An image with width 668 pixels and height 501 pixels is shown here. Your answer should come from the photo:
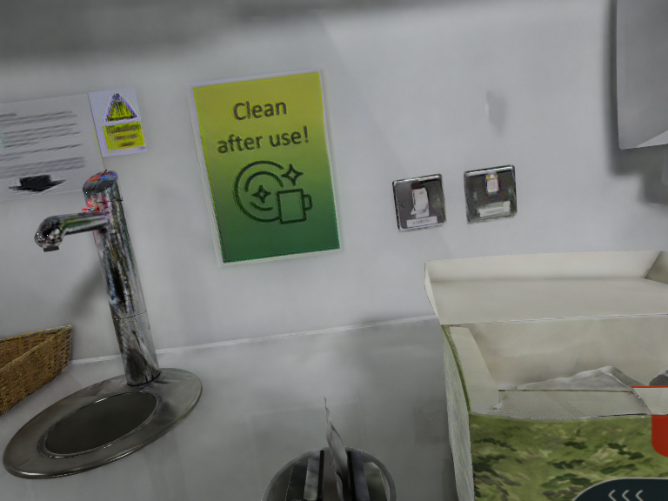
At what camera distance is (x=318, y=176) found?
2.041ft

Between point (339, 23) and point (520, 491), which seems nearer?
point (520, 491)

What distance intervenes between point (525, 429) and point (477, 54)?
1.908 feet

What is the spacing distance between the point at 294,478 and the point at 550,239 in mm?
647

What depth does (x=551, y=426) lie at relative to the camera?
20.1 cm

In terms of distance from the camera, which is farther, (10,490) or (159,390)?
(159,390)

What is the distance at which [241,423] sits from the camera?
432 millimetres

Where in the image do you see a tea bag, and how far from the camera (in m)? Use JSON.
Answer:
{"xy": [337, 458], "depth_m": 0.158}

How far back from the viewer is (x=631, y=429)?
19.5 cm

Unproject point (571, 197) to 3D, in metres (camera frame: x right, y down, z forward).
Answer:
(0.407, -0.092, 0.642)

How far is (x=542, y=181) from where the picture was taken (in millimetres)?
636

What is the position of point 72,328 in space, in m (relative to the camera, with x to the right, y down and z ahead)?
(-0.457, 0.136, 0.656)

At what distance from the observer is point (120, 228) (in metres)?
0.517

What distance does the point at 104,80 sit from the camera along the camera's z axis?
0.587 meters

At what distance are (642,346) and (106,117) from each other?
74.0cm

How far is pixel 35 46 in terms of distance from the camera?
1.889 feet

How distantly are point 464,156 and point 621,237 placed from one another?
1.046ft

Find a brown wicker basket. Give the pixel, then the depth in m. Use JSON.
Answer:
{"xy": [45, 357], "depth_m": 0.587}

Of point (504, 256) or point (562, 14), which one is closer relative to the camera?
point (504, 256)
